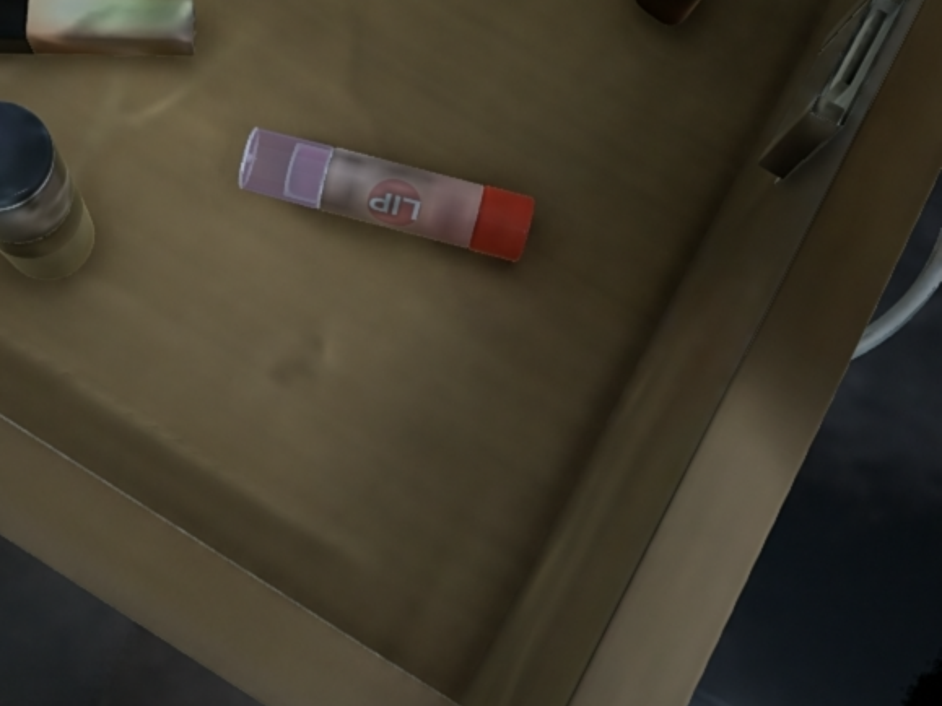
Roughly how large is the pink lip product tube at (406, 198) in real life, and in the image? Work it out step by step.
True size ≈ 5.2 cm
Endpoints: (325, 177), (528, 230)
Apparent size = √((528 - 325)² + (230 - 177)²) = 210 px
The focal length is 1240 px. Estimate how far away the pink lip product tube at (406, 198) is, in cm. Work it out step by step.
Depth = focal length × true size / apparent size = 1240 × 5.2 / 210 = 30.7 cm
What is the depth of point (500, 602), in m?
0.295
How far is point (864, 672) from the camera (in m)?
0.762
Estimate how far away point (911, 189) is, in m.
0.219
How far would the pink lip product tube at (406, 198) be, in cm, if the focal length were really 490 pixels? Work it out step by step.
Depth = focal length × true size / apparent size = 490 × 5.2 / 210 = 12.1 cm
